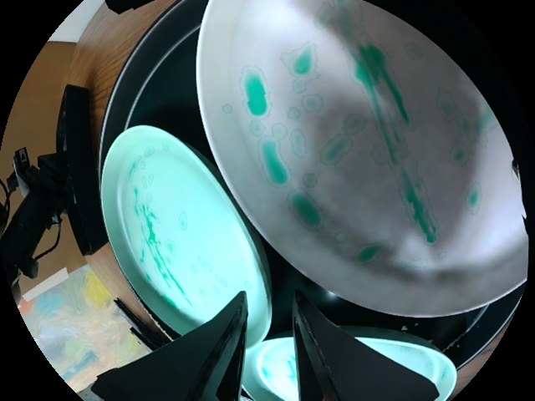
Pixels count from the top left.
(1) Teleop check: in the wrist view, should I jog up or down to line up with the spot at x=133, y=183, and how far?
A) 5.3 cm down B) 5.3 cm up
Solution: B) 5.3 cm up
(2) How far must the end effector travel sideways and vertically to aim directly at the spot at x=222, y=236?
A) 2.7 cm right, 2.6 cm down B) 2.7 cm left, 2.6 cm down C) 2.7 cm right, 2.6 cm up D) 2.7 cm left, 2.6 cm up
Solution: D) 2.7 cm left, 2.6 cm up
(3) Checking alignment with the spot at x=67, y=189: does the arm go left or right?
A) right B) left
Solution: B) left
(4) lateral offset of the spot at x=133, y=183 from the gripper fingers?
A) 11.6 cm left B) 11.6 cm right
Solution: A) 11.6 cm left
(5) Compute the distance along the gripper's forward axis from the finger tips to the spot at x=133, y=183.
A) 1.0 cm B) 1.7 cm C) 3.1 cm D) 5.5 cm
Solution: D) 5.5 cm
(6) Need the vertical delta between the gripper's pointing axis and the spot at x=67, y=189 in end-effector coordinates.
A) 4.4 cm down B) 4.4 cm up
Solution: B) 4.4 cm up
